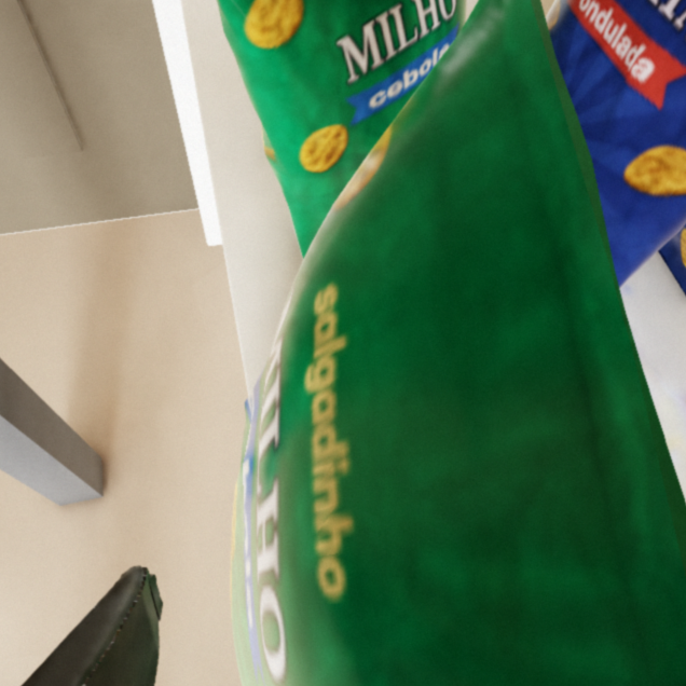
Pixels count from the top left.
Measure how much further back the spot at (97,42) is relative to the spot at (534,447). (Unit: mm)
Approximately 589 millimetres.
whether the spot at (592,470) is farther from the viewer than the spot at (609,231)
No.
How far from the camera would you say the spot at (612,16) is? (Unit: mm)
The spot at (612,16) sits about 280 millimetres away.
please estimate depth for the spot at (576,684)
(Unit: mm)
62 millimetres, roughly.
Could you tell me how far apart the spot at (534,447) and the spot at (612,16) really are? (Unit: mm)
The distance is about 292 millimetres.
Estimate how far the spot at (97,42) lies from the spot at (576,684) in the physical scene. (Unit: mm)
Best guess: 774 millimetres.
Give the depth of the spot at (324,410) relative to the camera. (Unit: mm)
I'd say 101 millimetres.
